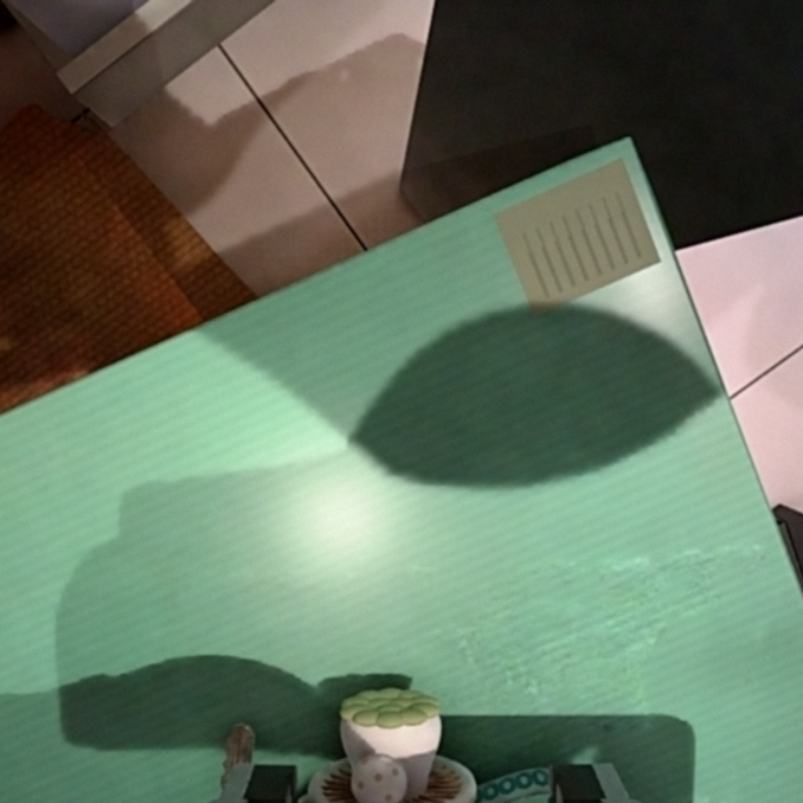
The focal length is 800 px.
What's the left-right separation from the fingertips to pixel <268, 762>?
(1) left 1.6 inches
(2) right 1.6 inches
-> (1) left 1.6 inches
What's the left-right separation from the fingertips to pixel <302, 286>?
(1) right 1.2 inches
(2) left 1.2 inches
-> (2) left 1.2 inches
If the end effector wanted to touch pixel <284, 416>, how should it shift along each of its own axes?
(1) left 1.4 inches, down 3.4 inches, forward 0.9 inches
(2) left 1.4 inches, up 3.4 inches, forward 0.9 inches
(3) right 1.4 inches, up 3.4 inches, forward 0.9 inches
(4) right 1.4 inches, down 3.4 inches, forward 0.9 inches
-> (2) left 1.4 inches, up 3.4 inches, forward 0.9 inches
